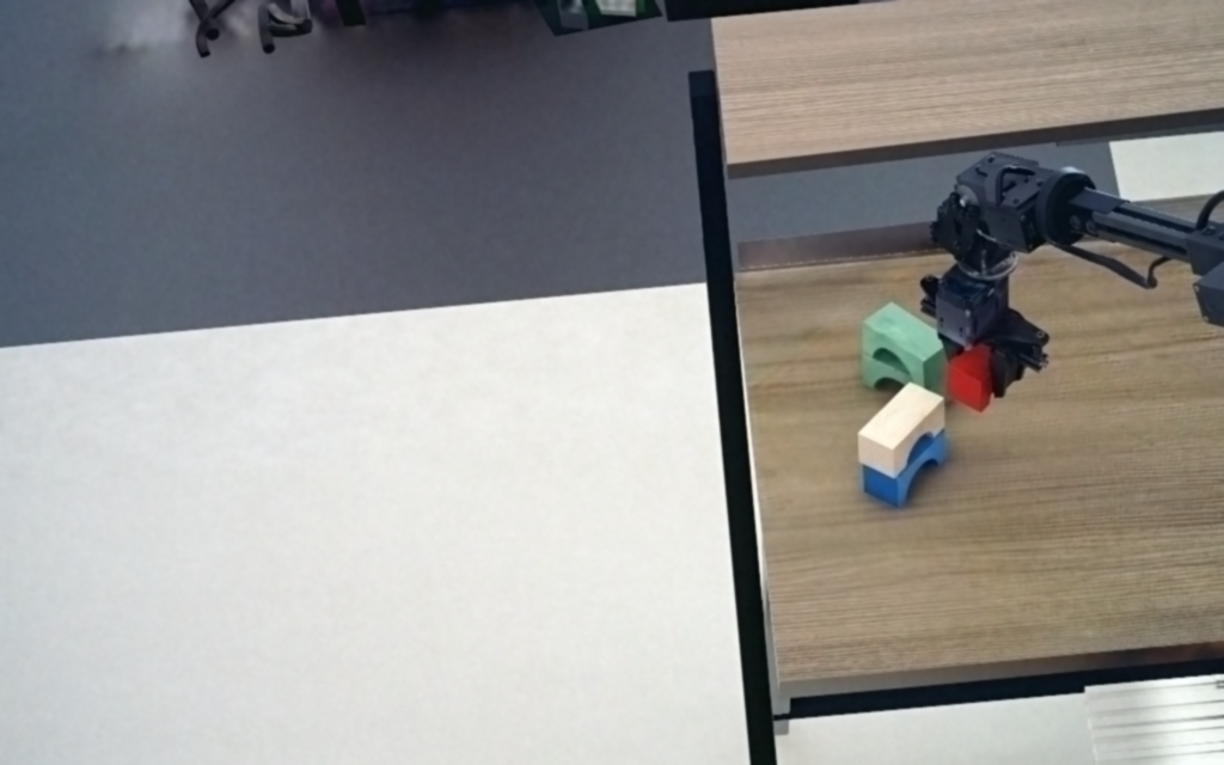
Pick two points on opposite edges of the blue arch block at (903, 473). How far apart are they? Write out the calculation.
Actual size ≈ 6.4 cm
Endpoints: (866, 493), (945, 453)
Size in pixels = √((945 - 866)² + (493 - 453)²) = 89 px
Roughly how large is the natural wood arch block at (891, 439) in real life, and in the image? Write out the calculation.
Actual size ≈ 7.0 cm
Endpoints: (866, 465), (937, 394)
Size in pixels = √((937 - 866)² + (465 - 394)²) = 100 px
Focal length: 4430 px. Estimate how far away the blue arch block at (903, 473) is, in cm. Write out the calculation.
Depth = focal length × actual size / size in pixels = 4430 × 6.4 / 89 = 318.6 cm
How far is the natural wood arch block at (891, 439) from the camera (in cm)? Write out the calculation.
Depth = focal length × actual size / size in pixels = 4430 × 7.0 / 100 = 310.1 cm
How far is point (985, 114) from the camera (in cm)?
315.2
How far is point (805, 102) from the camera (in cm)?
317.6
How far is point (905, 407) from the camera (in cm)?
305.2
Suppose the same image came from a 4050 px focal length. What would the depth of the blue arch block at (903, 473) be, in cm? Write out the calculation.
Depth = focal length × actual size / size in pixels = 4050 × 6.4 / 89 = 291.2 cm
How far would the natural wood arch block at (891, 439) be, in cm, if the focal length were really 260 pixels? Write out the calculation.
Depth = focal length × actual size / size in pixels = 260 × 7.0 / 100 = 18.2 cm
